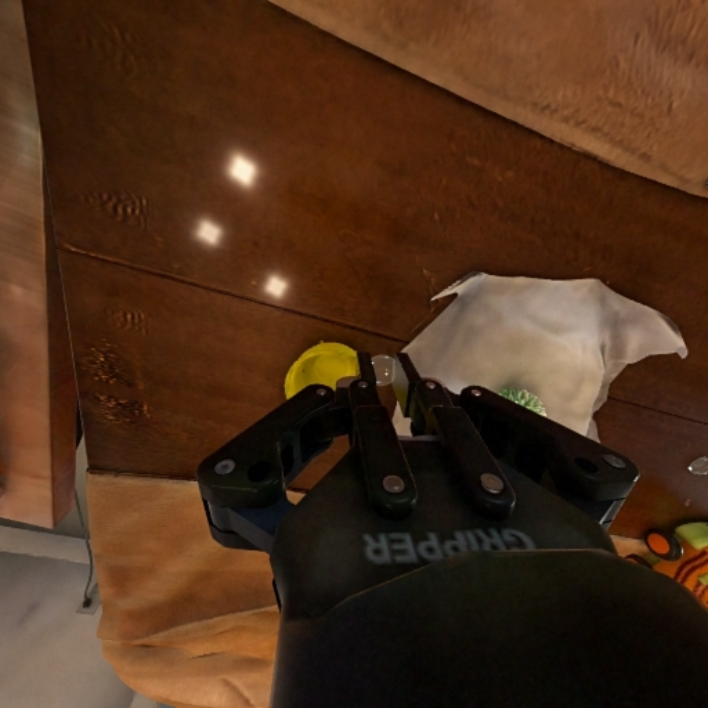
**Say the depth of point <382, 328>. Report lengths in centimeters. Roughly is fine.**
About 21cm.

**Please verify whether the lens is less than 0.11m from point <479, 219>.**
nope

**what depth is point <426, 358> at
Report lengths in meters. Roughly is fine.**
Close to 0.22m.

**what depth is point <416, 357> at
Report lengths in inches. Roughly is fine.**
Around 9in.

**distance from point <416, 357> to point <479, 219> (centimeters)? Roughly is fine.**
Just about 10cm.

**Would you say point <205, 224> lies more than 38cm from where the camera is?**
nope

